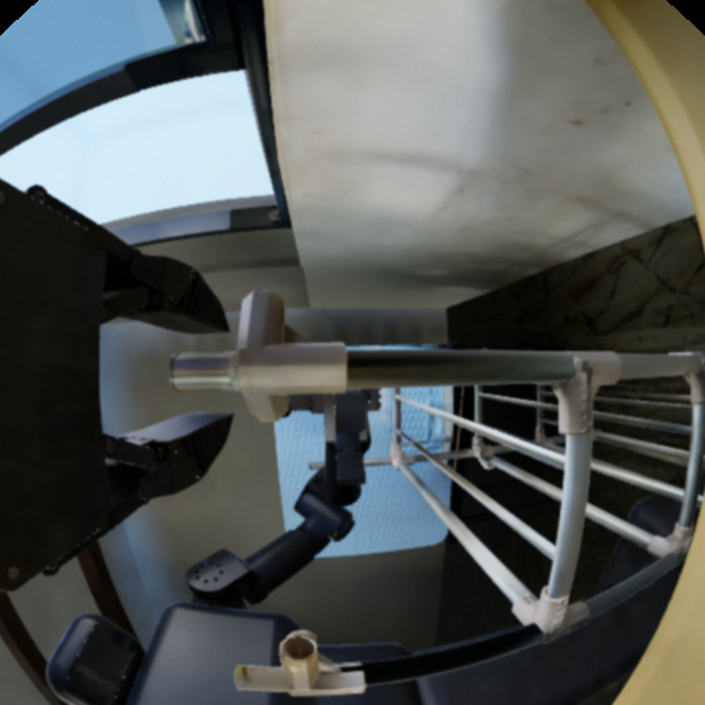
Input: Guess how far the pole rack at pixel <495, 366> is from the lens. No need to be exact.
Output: 7 inches
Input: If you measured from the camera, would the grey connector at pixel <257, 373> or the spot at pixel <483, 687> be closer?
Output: the grey connector at pixel <257, 373>
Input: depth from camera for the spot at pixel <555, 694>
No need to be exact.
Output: 8 inches
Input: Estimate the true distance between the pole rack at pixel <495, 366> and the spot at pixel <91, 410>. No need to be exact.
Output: 7 inches
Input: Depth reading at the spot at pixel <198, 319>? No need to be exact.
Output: 6 inches
